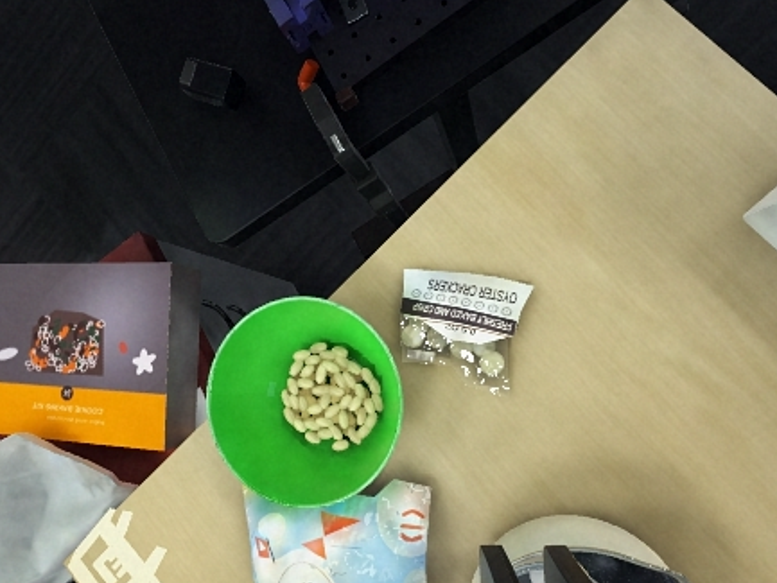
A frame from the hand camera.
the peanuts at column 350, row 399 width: 87 mm
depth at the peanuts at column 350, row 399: 415 mm
